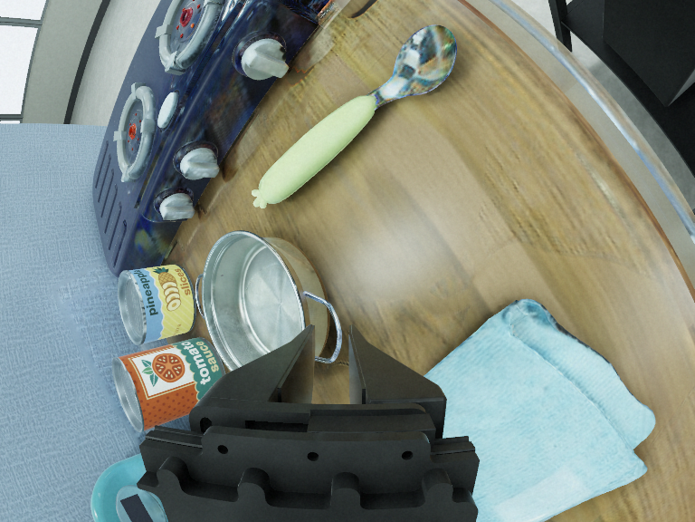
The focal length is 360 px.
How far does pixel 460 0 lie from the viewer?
0.137 m

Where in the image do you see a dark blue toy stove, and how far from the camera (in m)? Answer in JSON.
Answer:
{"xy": [197, 113], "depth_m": 0.205}

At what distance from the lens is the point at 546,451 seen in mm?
130

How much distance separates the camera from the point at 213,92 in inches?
7.70

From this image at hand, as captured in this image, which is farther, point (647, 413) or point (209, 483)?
point (647, 413)

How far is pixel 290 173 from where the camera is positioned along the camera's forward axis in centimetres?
19.2

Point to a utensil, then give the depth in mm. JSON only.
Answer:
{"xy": [419, 70], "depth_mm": 153}

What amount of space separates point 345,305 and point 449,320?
2.44 inches

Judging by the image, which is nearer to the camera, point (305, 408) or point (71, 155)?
point (305, 408)

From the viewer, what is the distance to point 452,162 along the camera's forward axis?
0.154m

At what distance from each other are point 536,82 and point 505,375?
0.128m

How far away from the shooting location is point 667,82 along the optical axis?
329mm

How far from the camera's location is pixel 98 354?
29.7 cm

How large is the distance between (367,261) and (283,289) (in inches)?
2.68

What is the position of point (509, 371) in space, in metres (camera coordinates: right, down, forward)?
(0.070, 0.048, 0.139)

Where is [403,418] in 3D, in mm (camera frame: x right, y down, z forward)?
(13, 37, 78)

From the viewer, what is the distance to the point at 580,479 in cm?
12.0

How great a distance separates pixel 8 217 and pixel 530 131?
0.500 m

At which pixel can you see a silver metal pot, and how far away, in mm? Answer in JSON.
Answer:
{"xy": [255, 269], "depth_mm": 242}

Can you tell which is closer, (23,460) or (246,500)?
(246,500)
